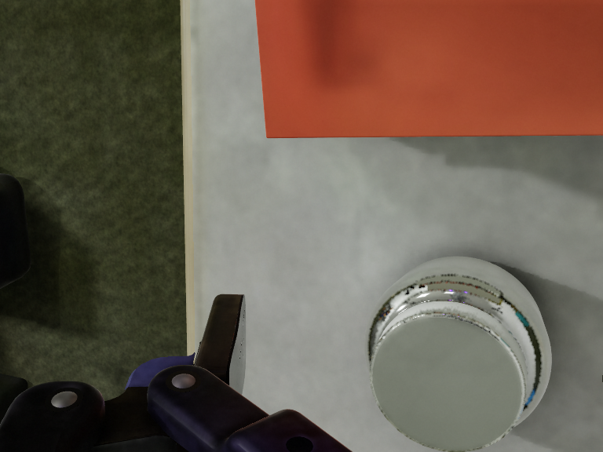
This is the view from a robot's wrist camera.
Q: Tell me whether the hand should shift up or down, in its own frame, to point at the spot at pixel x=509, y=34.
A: up
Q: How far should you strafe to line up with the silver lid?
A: 0.029 m to the right
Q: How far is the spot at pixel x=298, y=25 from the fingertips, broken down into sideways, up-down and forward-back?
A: 0.032 m to the left, 0.069 m up and 0.074 m forward
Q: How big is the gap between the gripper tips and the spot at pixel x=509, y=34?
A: 0.089 m
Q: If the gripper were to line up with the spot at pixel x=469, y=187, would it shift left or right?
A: right
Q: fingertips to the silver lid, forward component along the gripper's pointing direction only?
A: 0.078 m
